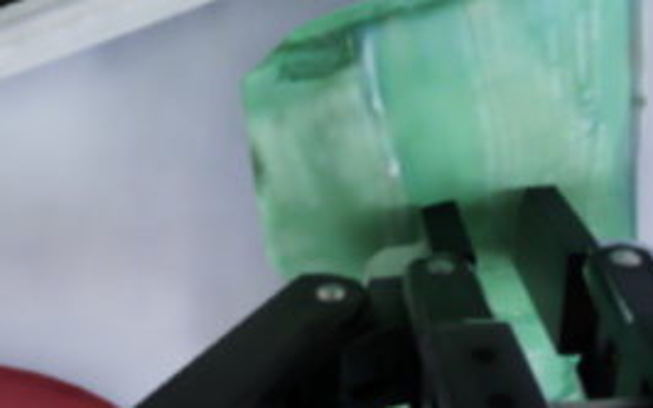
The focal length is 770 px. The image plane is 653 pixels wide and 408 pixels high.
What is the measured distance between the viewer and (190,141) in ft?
0.577

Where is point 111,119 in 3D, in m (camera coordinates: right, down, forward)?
(-0.047, -0.019, 0.171)

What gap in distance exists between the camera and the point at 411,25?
132mm

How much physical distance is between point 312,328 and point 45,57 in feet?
0.271

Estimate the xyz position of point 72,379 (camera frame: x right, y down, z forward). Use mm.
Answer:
(-75, 52, 236)

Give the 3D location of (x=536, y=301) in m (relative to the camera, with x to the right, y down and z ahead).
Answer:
(0.042, 0.019, 0.154)

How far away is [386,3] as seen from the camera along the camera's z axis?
13.1 cm

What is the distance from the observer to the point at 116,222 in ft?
0.632

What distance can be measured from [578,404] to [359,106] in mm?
62

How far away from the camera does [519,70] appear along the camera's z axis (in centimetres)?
14.1

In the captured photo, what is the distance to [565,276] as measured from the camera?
5.30 inches

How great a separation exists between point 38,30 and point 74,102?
0.020 meters

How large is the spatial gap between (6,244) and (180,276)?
43 mm

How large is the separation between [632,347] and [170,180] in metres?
0.114

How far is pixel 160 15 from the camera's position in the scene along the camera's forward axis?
0.149 m

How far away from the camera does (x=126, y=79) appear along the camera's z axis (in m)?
0.164

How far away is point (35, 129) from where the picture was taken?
0.173 m
